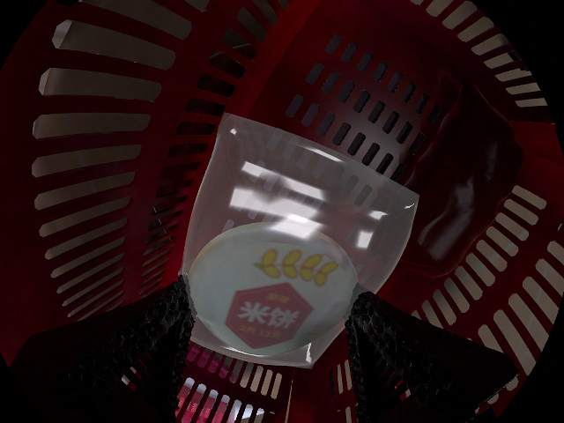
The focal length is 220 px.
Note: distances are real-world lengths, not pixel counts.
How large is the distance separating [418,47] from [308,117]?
9.4cm

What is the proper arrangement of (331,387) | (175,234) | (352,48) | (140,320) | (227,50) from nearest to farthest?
(140,320), (227,50), (352,48), (175,234), (331,387)

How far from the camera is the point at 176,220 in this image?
133 mm

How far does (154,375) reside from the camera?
0.056m

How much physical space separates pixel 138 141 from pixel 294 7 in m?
0.109

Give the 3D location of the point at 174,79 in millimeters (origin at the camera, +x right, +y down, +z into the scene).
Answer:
(-40, -50, 65)

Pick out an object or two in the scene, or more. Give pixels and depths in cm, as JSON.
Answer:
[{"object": "dark red packet", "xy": [456, 166], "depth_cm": 8.3}, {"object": "red basket", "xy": [298, 32], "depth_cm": 10.6}]

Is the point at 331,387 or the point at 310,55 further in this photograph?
the point at 331,387

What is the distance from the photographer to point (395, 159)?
4.90 inches

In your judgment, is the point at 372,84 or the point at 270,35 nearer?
the point at 270,35

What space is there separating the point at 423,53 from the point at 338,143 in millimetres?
91

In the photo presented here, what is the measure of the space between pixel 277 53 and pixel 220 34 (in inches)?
2.09

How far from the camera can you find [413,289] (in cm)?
14.3

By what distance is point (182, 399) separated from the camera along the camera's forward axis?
33.4 cm

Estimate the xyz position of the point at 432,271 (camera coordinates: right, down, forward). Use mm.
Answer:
(88, 35, 102)

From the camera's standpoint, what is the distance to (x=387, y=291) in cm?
15.9

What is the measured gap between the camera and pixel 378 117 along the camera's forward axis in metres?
0.119

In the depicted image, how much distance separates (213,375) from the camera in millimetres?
159
